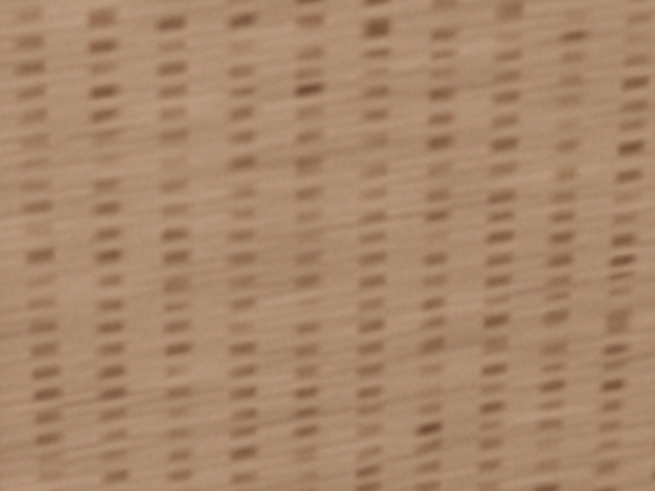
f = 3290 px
How far is pixel (x=466, y=223) from pixel (x=196, y=215) in centimeters? Round it.
15
How far is pixel (x=261, y=131) from pixel (x=95, y=8) in centimeters? Round it.
12
How far is pixel (x=533, y=312) from pixel (x=105, y=407) in centimeters? Round it.
24
Depth to pixel (x=196, y=215), please. [centimeters] Round it.
166
